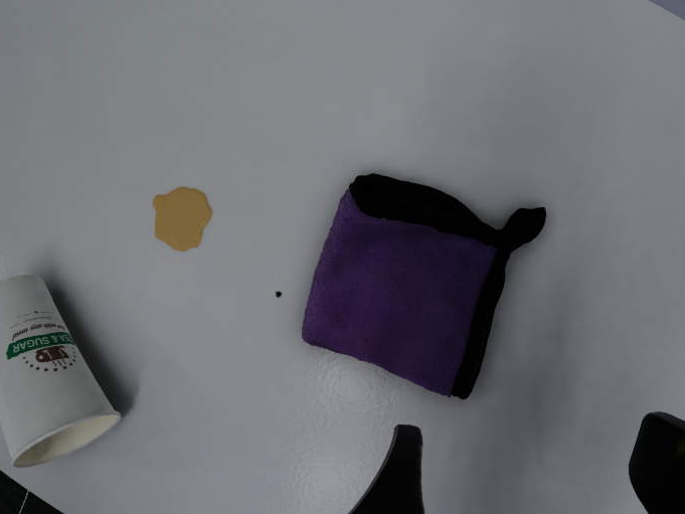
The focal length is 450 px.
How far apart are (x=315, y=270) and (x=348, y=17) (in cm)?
18.6

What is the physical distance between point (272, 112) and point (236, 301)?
0.425 feet

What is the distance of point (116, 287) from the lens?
0.976ft

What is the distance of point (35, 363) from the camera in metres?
0.23

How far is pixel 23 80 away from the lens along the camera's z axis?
325 millimetres

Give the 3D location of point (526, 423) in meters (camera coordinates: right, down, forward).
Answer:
(0.120, 0.109, 0.265)

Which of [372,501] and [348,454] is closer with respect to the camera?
[372,501]

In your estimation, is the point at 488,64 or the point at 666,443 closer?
the point at 666,443

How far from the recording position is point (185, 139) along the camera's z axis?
0.30 metres

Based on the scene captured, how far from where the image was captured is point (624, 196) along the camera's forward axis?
27.2 cm

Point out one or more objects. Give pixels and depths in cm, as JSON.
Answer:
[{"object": "white paper cup", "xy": [52, 411], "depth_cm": 22.1}, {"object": "purple rag", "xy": [408, 278], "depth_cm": 26.2}]

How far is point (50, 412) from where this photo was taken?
22.0 centimetres

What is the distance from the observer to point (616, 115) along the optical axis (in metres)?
0.28

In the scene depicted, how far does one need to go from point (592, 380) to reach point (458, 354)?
103 mm

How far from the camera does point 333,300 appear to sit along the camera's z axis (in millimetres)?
270

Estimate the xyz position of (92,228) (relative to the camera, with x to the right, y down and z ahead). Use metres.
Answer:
(-0.188, -0.023, 0.303)

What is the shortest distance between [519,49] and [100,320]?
1.186 feet
